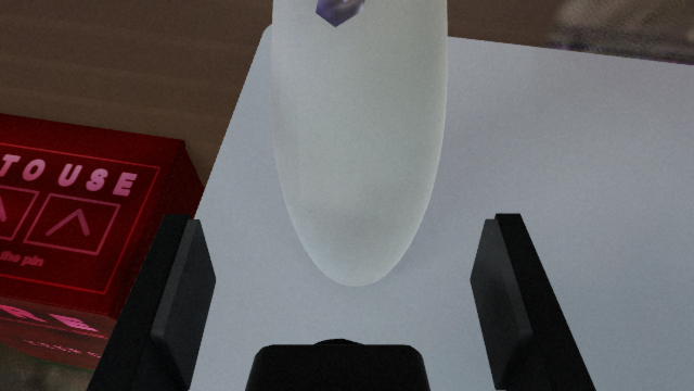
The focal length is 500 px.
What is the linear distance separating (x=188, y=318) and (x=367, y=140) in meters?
0.08

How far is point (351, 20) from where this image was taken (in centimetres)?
13.4

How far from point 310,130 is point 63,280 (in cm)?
49.2

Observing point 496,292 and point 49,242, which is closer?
point 496,292

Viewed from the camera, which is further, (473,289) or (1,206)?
(1,206)

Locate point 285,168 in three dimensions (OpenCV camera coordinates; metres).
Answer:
(-0.025, -0.011, 0.203)

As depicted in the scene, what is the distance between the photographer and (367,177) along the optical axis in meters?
0.18

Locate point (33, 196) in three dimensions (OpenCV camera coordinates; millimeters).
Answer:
(-377, 1, 599)

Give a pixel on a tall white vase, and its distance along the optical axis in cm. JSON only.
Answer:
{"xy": [371, 194], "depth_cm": 19.3}

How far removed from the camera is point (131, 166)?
0.62 metres

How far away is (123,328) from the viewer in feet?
0.36

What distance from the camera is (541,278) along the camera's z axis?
119mm

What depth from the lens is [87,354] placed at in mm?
833

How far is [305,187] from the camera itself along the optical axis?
199 mm

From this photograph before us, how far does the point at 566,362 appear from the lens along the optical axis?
103mm

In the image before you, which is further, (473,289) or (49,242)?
(49,242)

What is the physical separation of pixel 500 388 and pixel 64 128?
677 millimetres

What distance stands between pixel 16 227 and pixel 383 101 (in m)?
0.58
